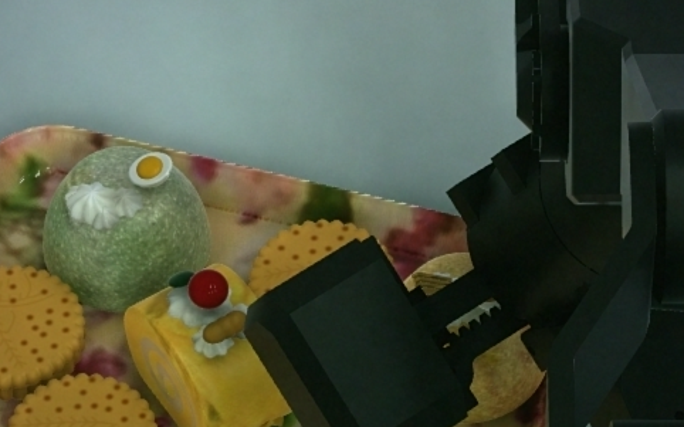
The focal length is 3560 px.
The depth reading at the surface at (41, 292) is 46.2 in.
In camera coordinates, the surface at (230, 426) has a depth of 44.4 in.
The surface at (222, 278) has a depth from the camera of 43.9 in.
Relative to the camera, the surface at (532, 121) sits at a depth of 35.5 in.
